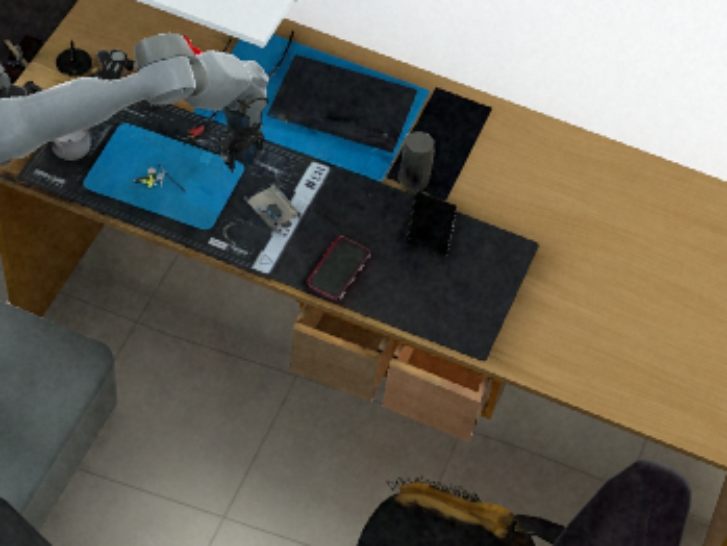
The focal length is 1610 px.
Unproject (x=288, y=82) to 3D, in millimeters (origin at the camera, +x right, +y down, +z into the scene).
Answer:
(-171, -435, 3671)

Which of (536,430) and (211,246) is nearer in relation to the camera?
(211,246)

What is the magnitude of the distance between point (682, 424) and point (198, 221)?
109.3 centimetres

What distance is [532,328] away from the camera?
3.33m

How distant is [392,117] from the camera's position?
11.920 ft

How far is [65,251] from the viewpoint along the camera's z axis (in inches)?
165.85

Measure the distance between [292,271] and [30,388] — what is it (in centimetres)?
81.8

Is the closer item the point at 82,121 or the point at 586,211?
the point at 82,121

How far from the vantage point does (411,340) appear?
129.70 inches

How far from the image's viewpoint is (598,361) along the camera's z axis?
3.30 metres

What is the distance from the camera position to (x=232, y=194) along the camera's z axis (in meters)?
3.48

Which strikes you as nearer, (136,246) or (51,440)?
(51,440)

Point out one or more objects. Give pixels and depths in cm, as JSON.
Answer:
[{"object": "dark mat", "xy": [307, 92], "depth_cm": 365.7}, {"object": "blue mat", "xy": [203, 169], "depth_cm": 350.6}, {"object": "plain black desk mat", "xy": [446, 313], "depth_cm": 333.6}, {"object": "black printed work mat", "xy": [51, 169], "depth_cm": 347.6}, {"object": "red framed phone", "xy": [328, 274], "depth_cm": 335.8}]

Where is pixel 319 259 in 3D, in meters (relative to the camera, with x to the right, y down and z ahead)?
(-0.092, -0.029, 3.392)

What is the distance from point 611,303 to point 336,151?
697mm

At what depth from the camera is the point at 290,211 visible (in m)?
3.46

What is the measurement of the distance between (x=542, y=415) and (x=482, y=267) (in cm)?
88.1

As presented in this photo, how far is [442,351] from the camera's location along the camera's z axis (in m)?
3.29
